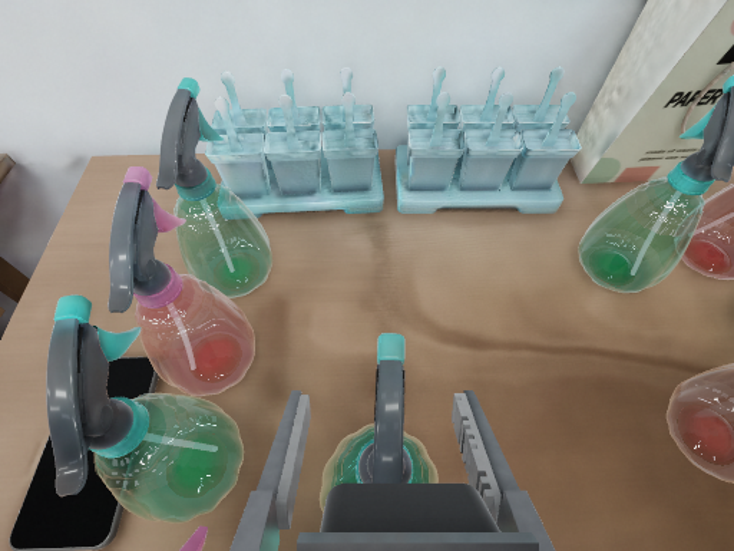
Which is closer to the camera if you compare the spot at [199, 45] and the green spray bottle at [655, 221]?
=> The closer one is the green spray bottle at [655, 221].
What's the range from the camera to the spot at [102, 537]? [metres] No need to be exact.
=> Somewhere near 0.30 metres.
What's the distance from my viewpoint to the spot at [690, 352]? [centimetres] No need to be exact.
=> Around 40 centimetres.
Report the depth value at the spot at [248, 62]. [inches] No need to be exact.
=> Close to 18 inches.
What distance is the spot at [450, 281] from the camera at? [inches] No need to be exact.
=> Close to 18 inches.
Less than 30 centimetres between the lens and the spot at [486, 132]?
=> no
